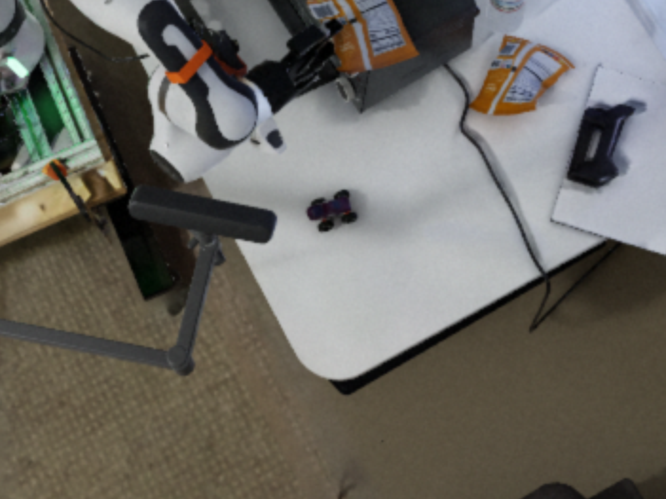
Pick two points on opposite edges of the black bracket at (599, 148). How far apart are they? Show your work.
Actual span ≈ 13.7 cm
Opposite edges: (589, 185), (610, 108)
Apparent span = √((610 - 589)² + (185 - 108)²) = 80 px
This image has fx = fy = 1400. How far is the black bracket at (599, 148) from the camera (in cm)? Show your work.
Depth = focal length × actual span / apparent span = 1400 × 13.7 / 80 = 239.8 cm
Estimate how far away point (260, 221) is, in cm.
164.2
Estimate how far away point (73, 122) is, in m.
2.356
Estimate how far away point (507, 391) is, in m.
2.956
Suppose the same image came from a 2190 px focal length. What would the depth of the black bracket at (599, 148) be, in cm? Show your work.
Depth = focal length × actual span / apparent span = 2190 × 13.7 / 80 = 375.0 cm
